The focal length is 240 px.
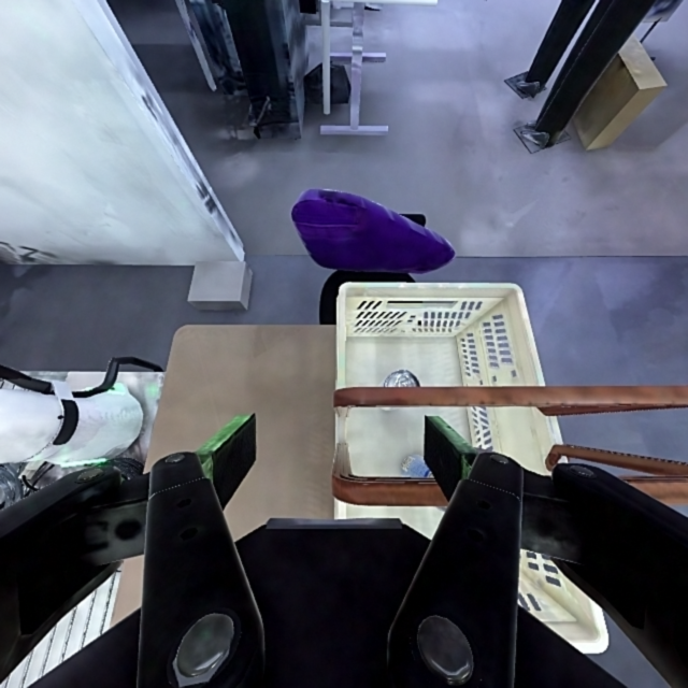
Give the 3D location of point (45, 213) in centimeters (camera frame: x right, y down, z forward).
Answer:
(-146.6, -64.2, 119.8)

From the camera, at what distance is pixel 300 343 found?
1.679ft

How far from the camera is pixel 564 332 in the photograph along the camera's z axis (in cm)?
146.1

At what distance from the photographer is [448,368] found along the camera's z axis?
1.605 ft

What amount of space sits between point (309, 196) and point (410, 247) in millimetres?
389

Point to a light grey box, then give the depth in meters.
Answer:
[209,277], 1.427 meters

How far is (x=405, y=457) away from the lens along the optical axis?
43.5cm

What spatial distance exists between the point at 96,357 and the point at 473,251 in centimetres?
241.3

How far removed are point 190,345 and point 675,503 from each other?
2.061 feet

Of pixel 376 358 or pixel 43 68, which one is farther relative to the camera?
pixel 43 68

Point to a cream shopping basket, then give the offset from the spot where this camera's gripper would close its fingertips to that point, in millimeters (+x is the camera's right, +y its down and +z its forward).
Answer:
(370, 470), offset (49, 180, 306)

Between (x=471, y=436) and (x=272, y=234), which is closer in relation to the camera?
(x=471, y=436)

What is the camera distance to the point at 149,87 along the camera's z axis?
84.4 centimetres

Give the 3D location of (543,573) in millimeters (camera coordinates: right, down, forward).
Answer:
(233, 268, 285)

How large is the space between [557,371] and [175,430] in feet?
5.886

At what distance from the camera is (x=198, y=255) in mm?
1495

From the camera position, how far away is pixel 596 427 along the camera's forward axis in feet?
4.262

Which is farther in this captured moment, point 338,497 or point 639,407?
point 639,407

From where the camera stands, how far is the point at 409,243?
0.858 meters
